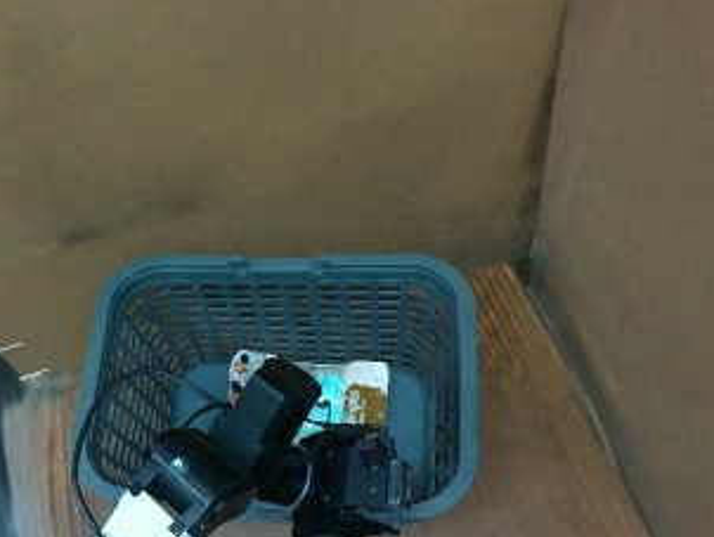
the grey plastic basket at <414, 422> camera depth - 114.0 cm
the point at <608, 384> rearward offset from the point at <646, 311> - 17.8 cm
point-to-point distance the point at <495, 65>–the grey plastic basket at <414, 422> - 47.9 cm
